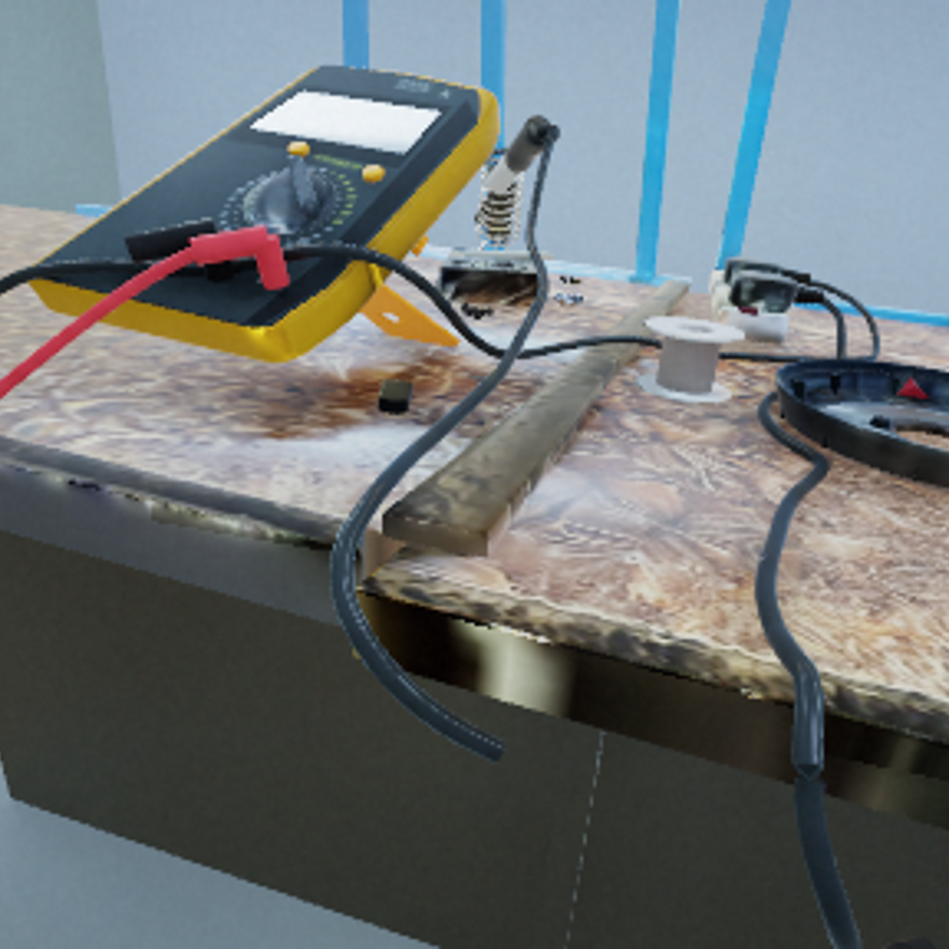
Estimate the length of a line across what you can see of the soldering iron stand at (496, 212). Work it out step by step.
Physical span ~ 12.1 cm
Opposite edges: (485, 302), (505, 148)
Span in pixels = sqrt((505 - 485)**2 + (302 - 148)**2) = 155 px
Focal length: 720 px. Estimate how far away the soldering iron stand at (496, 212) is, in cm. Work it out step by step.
Depth = focal length * physical span / span in pixels = 720 * 12.1 / 155 = 56.2 cm
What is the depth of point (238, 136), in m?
0.372
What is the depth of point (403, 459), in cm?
24.2
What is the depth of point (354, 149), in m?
0.356
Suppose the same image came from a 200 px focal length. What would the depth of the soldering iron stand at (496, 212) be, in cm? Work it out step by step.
Depth = focal length * physical span / span in pixels = 200 * 12.1 / 155 = 15.6 cm
